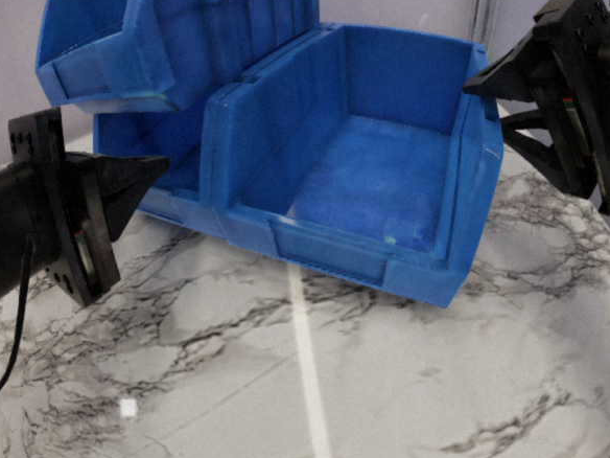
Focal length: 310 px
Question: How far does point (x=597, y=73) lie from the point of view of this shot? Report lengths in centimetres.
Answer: 6.8 centimetres

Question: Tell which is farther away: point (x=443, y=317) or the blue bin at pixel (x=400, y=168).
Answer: the blue bin at pixel (x=400, y=168)

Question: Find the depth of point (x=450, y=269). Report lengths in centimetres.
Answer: 13.7 centimetres

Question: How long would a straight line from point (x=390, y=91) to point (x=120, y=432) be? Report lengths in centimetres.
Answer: 39.0 centimetres

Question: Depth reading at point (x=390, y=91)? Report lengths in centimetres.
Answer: 30.1 centimetres

